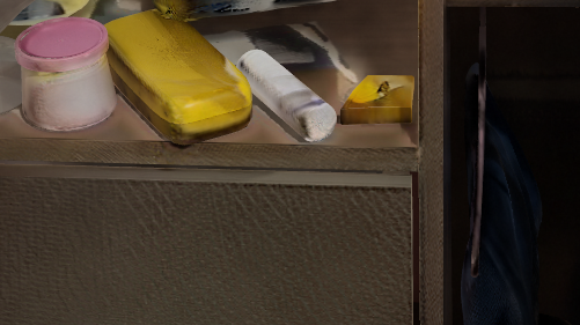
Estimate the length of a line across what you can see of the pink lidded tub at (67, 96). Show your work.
Actual span ≈ 6.7 cm
Edge pixels: (22, 101), (114, 88)
Apparent span = √((114 - 22)² + (101 - 88)²) = 93 px
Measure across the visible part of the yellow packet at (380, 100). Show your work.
Actual span ≈ 4.5 cm
Edge pixels: (347, 100), (412, 100)
Apparent span = 412 - 347 = 65 px
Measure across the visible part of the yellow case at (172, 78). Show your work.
Actual span ≈ 7.6 cm
Edge pixels: (139, 112), (209, 41)
Apparent span = √((209 - 139)² + (112 - 41)²) = 100 px
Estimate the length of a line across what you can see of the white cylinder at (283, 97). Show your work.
Actual span ≈ 2.9 cm
Edge pixels: (272, 110), (299, 80)
Apparent span = √((299 - 272)² + (110 - 80)²) = 40 px
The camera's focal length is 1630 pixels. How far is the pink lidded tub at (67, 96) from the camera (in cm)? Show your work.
Distance = focal length · actual span / apparent span = 1630 · 6.7 / 93 = 117.4 cm
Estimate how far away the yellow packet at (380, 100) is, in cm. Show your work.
Distance = focal length · actual span / apparent span = 1630 · 4.5 / 65 = 112.8 cm
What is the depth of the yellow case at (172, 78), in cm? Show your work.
Distance = focal length · actual span / apparent span = 1630 · 7.6 / 100 = 123.9 cm
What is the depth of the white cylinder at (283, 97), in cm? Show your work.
Distance = focal length · actual span / apparent span = 1630 · 2.9 / 40 = 118.2 cm
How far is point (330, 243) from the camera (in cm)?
115.5
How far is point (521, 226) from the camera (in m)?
1.361
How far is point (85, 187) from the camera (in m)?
1.157
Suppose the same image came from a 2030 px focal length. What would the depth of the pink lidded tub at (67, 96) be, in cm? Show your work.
Distance = focal length · actual span / apparent span = 2030 · 6.7 / 93 = 146.2 cm
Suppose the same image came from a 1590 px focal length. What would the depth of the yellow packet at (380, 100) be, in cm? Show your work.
Distance = focal length · actual span / apparent span = 1590 · 4.5 / 65 = 110.1 cm
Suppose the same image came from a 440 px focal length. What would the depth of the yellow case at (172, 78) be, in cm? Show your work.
Distance = focal length · actual span / apparent span = 440 · 7.6 / 100 = 33.4 cm
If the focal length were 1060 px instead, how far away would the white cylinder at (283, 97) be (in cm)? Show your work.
Distance = focal length · actual span / apparent span = 1060 · 2.9 / 40 = 76.8 cm
